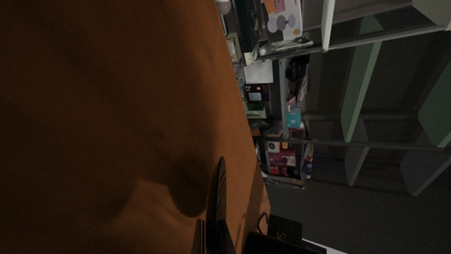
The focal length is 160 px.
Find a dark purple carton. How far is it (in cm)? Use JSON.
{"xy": [261, 94], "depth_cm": 148.6}
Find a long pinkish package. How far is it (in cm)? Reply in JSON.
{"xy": [304, 85], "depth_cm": 129.4}
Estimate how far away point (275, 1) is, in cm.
88.4
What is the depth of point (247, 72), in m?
1.377
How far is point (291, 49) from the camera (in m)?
1.084
